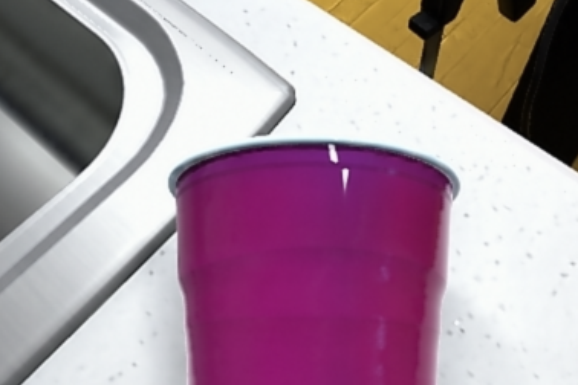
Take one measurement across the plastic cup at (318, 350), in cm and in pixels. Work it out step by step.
Physical span ≈ 6.6 cm
Endpoints: (186, 350), (438, 350)
Apparent span = 438 − 186 = 252 px
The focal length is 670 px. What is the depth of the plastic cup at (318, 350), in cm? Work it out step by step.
Distance from the camera = focal length × physical span / apparent span = 670 × 6.6 / 252 = 17.5 cm
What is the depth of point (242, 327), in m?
0.164
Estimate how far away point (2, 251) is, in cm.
25.4
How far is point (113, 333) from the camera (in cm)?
23.4
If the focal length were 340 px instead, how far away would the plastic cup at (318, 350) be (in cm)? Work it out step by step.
Distance from the camera = focal length × physical span / apparent span = 340 × 6.6 / 252 = 8.9 cm
